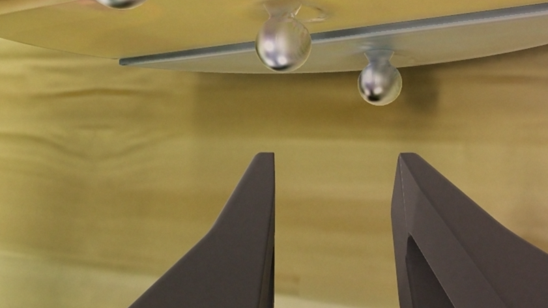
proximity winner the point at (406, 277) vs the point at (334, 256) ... point at (406, 277)
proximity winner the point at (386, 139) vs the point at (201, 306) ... point at (201, 306)
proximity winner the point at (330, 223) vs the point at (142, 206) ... point at (330, 223)
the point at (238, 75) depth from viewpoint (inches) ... 15
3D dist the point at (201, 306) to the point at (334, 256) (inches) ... 11
